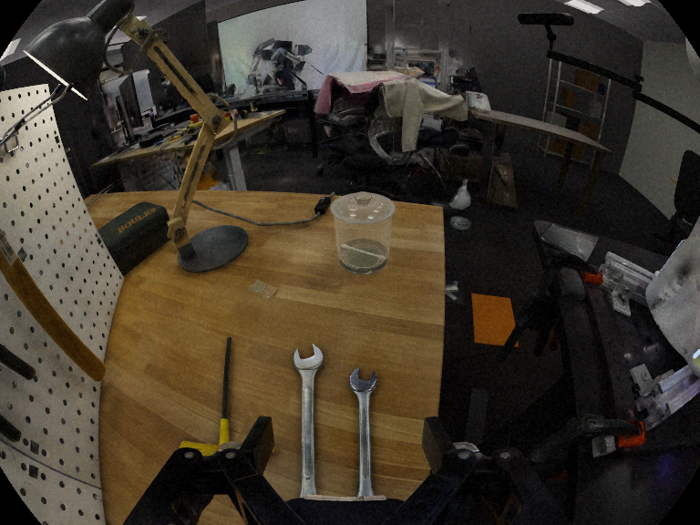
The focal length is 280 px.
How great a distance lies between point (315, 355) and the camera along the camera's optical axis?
1.027ft

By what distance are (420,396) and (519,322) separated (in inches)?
9.66

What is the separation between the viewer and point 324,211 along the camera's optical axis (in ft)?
1.900

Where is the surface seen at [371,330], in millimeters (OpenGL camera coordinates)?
(27, -87, -349)

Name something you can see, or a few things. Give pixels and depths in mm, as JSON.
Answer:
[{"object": "small wrench", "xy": [359, 387], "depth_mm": 279}, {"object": "large wrench", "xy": [307, 431], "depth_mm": 241}, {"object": "desk lamp", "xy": [223, 244], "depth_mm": 495}, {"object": "clear container", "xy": [355, 246], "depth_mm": 393}, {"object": "dark green case", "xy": [124, 236], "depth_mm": 427}]

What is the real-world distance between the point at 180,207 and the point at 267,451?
449 mm

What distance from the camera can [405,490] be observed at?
0.195 meters

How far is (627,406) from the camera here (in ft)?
0.524

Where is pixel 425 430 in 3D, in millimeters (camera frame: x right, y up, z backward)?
(42, -94, -133)

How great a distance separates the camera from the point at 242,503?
68mm

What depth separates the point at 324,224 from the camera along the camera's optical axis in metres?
0.553

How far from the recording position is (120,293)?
40.4 cm

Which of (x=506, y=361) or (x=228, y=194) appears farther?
(x=506, y=361)

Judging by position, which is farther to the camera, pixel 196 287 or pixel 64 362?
pixel 196 287

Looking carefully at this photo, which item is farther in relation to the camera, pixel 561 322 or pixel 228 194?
pixel 228 194

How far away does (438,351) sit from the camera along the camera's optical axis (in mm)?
318

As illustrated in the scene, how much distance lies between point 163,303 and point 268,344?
0.709ft

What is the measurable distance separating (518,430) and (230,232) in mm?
740
